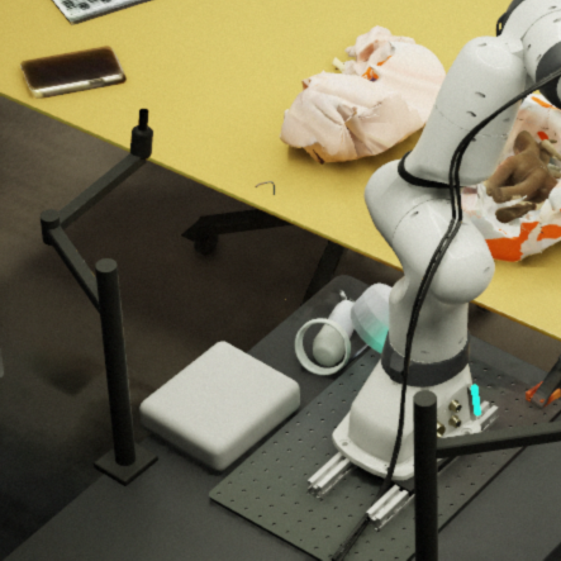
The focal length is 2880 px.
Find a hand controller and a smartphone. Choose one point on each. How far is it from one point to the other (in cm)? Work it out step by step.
Hand controller: at (327, 340), depth ≈ 426.4 cm
Smartphone: at (41, 77), depth ≈ 478.4 cm
Offset across the image ≈ 63.4 cm
Depth offset = 478.4 - 426.4 = 52.0 cm
Straight-line distance = √(offset across the image² + depth offset²) = √(63.4² + 52.0²) = 82.0 cm
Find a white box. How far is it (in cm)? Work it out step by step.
Pixel: (228, 393)
Edges: (171, 445), (267, 366)
Apparent span = √((267 - 171)² + (445 - 366)²) = 124 px
Real span ≈ 18.5 cm
Distance from the camera = focal length · real span / apparent span = 2880 · 18.5 / 124 = 429.7 cm
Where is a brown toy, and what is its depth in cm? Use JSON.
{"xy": [514, 179], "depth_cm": 450.0}
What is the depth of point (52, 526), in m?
4.026
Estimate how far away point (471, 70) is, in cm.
377.7
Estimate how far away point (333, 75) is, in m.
4.567
